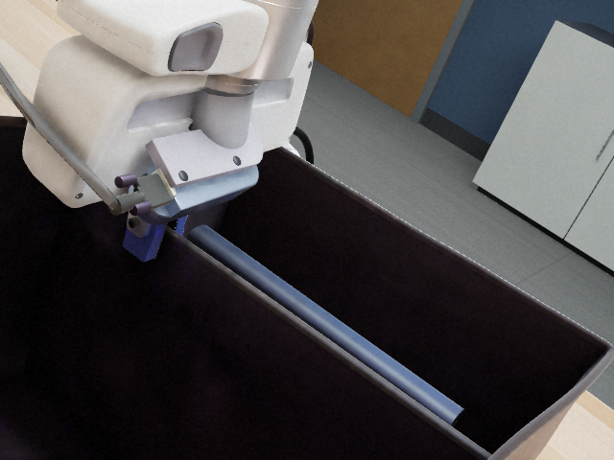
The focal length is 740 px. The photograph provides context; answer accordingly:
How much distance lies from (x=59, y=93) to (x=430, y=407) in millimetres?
272

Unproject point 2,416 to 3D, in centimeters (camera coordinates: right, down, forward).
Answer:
(-21.3, 13.1, 51.5)

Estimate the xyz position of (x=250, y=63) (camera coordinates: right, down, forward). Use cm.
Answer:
(-2.8, -8.2, 36.4)

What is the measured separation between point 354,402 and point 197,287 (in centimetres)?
11.8

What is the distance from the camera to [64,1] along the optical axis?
332 mm

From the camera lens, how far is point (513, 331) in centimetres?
53.3

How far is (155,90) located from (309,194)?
0.265 m

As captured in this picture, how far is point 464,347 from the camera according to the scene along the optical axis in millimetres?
555

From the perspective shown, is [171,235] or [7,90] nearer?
[7,90]

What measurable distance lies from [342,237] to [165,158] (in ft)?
0.803

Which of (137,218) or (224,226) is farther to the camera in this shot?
(224,226)

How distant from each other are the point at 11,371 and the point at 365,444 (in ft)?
0.941

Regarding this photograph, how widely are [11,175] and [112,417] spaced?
0.178 meters

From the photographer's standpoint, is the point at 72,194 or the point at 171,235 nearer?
the point at 72,194

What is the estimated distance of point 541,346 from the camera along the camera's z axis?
0.526m

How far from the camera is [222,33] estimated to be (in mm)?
340

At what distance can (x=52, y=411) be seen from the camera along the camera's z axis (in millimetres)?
534

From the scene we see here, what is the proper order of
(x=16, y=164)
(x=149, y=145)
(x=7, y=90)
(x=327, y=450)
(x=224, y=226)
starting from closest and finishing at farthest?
(x=7, y=90)
(x=149, y=145)
(x=327, y=450)
(x=16, y=164)
(x=224, y=226)

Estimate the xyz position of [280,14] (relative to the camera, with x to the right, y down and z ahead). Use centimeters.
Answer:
(-1.3, -10.5, 35.9)

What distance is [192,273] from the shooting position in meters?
0.447

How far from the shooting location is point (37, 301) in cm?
52.6

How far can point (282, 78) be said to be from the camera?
389 mm

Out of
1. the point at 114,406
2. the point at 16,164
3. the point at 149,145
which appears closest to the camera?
the point at 149,145
